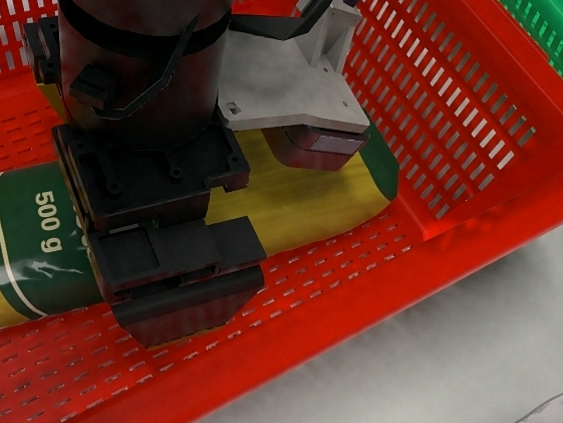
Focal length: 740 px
Query: Can you tell how far pixel x=313, y=243 is from the camera?
Result: About 0.387 metres.
Query: Can you tell how far pixel x=538, y=21 is from the camera?
Result: About 0.406 metres.
Query: Can you tell how far pixel x=420, y=207 is from the camera?
Result: About 0.406 metres.
Query: Can you tell how far pixel x=146, y=278 is from the camera?
Result: About 0.258 metres.
